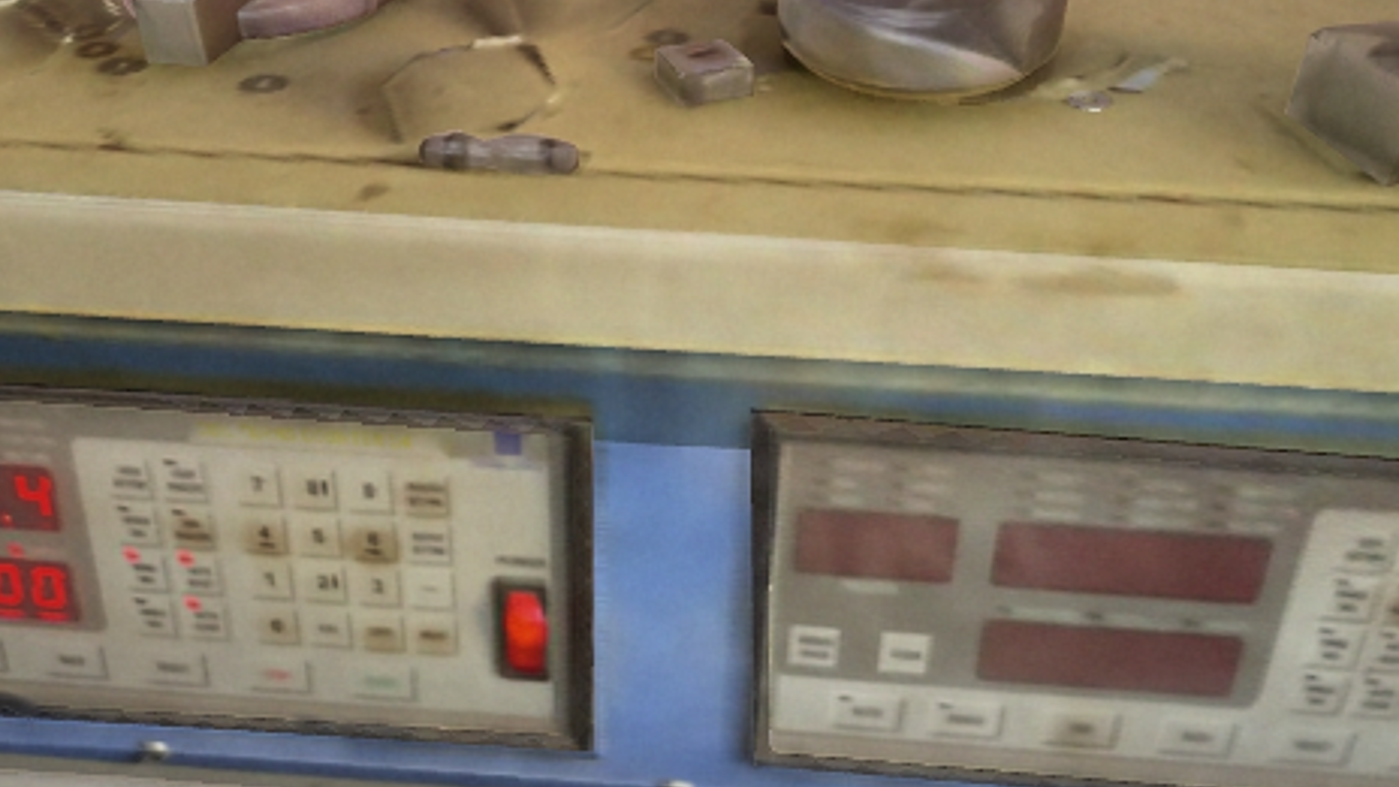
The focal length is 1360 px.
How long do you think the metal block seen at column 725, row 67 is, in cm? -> Approximately 2.4 centimeters.
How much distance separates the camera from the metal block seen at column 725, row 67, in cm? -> Approximately 32.7 centimeters.
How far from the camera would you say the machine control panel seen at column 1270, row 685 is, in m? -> Approximately 0.335 meters.
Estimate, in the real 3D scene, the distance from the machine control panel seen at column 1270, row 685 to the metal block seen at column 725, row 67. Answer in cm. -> Approximately 20.1 centimeters.
